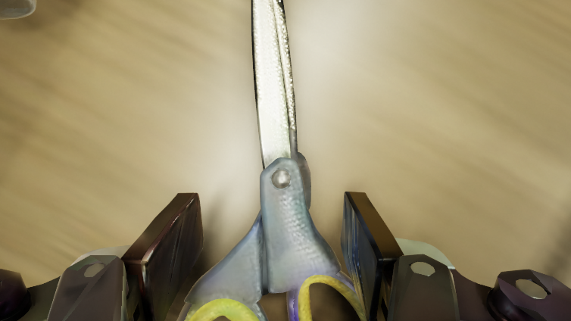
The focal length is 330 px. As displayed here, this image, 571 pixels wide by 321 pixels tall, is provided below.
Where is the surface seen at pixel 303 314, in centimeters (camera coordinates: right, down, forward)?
(0.7, 5.8, 12.4)

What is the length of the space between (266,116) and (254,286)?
0.217 ft

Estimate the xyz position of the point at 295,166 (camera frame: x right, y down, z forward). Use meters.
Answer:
(0.004, 0.002, 0.128)

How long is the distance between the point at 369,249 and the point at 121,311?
5.6 cm

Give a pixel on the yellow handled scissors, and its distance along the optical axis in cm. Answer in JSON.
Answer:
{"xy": [300, 261], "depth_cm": 12.6}

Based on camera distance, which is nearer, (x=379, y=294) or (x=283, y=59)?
(x=379, y=294)

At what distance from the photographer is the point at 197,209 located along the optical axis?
107 millimetres

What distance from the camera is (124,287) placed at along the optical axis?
0.218 ft

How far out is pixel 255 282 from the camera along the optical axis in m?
0.127

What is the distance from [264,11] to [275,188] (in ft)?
0.232

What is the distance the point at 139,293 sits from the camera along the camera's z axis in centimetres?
7.6

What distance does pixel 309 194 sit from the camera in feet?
0.443

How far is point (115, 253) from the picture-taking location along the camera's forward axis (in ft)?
0.272

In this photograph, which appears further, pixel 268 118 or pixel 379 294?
pixel 268 118

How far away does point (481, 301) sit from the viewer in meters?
0.068

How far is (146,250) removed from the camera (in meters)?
0.078

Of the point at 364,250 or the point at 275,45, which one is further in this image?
the point at 275,45

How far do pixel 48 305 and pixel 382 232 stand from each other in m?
0.076
